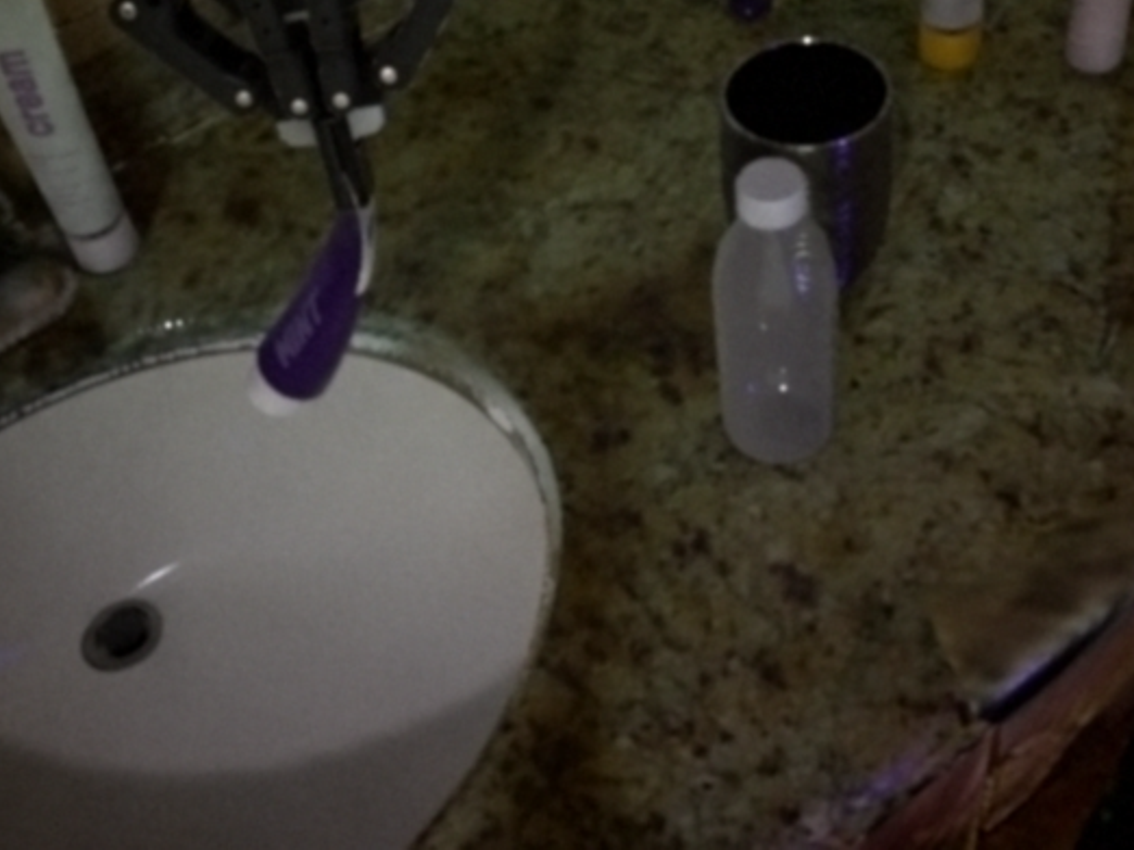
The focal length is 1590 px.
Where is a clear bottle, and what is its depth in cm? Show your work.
Pixel: (794, 383)
Opposite edges: (716, 331), (838, 331)
Span in pixels = 838 - 716 = 122 px
True span ≈ 5.1 cm
Distance = focal length · true span / span in pixels = 1590 · 5.1 / 122 = 66.5 cm
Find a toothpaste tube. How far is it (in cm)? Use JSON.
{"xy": [329, 331], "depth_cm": 60.3}
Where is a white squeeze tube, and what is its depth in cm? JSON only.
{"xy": [950, 5], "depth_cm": 86.6}
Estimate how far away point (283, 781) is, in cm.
82.7
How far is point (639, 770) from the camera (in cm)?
64.5
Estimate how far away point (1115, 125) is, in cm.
85.5
